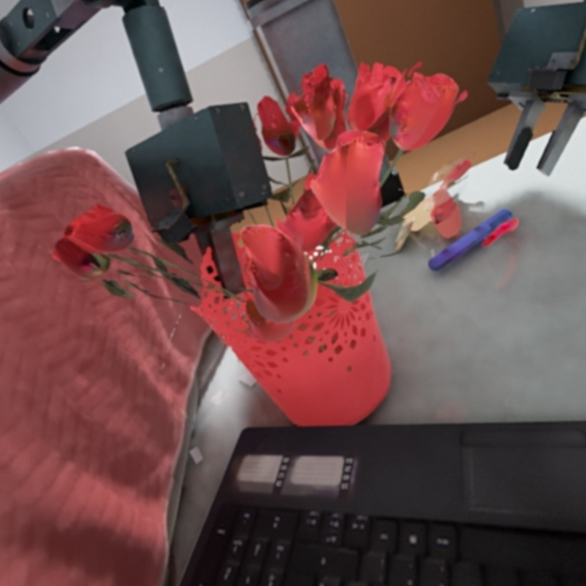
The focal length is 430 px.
<question>For this image, is the camera closer to the red artificial flower at column 115, row 234 or not, when compared with point column 303, row 530? Return a boolean.</question>
<answer>False</answer>
<question>What's the camera depth reading for point column 313, row 133? Use millimeters.</question>
<answer>Approximately 382 millimetres.</answer>
<question>So which is further, point column 535, row 44 or point column 166, row 17?</question>
<answer>Point column 535, row 44.</answer>
